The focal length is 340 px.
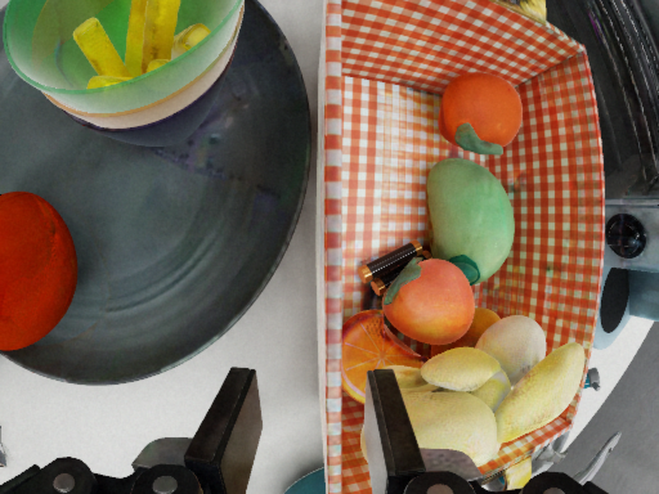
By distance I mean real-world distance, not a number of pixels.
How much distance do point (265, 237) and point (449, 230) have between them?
0.349 feet

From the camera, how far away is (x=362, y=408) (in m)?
0.20

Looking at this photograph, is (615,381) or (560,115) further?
(615,381)

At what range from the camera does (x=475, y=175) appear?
7.23 inches

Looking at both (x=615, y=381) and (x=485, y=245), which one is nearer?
(x=485, y=245)

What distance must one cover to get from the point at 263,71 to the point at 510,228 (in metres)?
0.17

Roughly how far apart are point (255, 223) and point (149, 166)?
0.07 m

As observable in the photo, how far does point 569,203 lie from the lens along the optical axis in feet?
0.59

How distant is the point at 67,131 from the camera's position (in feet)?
0.49

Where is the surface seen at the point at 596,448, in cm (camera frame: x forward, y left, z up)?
(57.6, -69.8, -52.6)

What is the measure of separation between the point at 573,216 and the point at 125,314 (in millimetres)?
281

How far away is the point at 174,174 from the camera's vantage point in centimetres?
17.5

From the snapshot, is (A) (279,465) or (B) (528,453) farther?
(A) (279,465)

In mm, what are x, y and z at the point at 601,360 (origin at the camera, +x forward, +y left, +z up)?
(341, -375, -157)

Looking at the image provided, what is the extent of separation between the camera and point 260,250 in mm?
176

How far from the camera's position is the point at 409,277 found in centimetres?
18.2

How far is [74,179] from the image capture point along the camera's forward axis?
15.5 cm
